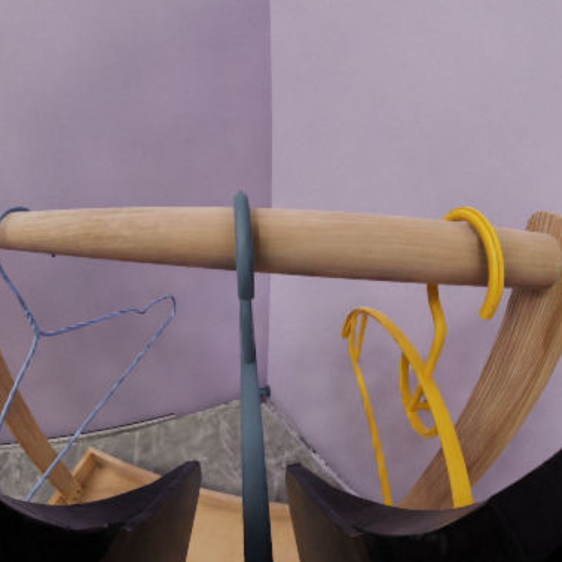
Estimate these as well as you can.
What distance separates the yellow hanger located at (x=433, y=402) from the spot at (x=385, y=284)?
10.7 inches

Tell me the distance from the camera to the wooden clothes rack located at (x=534, y=254).
3.8 inches

Which is closest to the camera between the blue-grey hanger located at (x=254, y=495) and the yellow hanger located at (x=433, y=402)?
The blue-grey hanger

The spot at (x=497, y=100) is it farther from camera than the spot at (x=97, y=454)?
No

Compare the depth of the spot at (x=26, y=414) and the spot at (x=497, y=359). Which is farther?
The spot at (x=26, y=414)

What's the z-distance of the spot at (x=124, y=147) from the camera?
15.4 inches

